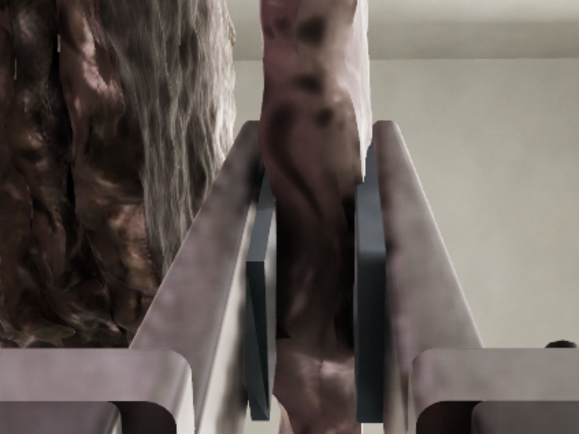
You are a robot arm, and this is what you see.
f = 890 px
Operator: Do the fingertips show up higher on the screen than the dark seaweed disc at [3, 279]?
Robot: Yes.
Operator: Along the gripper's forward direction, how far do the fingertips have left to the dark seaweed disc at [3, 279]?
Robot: Approx. 2.9 centimeters.
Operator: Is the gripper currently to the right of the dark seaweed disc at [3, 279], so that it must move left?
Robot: Yes.
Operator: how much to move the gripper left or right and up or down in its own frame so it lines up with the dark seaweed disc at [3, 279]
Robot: 6.3 centimeters to the left and 3.2 centimeters down.
